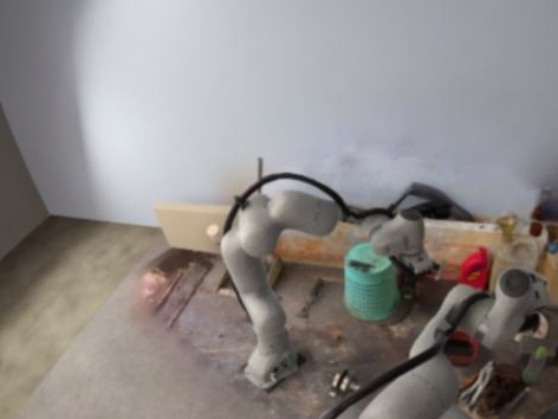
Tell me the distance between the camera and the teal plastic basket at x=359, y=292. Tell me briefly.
Approximately 1503 millimetres.
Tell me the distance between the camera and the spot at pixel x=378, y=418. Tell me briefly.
Approximately 567 millimetres.
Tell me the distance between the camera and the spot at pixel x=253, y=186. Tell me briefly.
Approximately 1107 millimetres.
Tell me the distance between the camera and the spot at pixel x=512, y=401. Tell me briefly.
Approximately 1068 millimetres.
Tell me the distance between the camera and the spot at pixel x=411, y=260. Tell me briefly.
Approximately 1171 millimetres.
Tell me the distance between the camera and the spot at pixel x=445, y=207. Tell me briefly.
Approximately 1529 millimetres.
